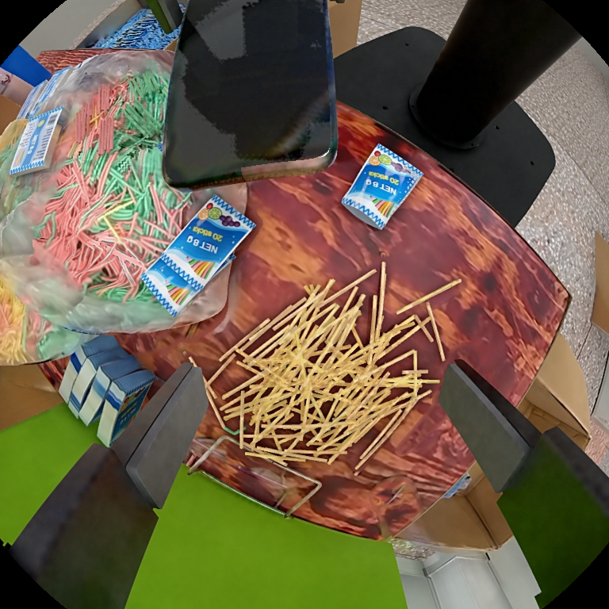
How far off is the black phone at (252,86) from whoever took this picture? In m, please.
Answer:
Approximately 0.074 metres.
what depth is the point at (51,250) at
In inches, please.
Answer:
Approximately 8.1 inches.
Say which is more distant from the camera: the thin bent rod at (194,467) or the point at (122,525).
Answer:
The thin bent rod at (194,467).
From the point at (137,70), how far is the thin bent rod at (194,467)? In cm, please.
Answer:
Approximately 55.4 centimetres.
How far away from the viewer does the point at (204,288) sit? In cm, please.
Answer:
Approximately 26.4 centimetres.
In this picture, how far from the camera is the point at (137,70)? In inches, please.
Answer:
Approximately 9.2 inches.
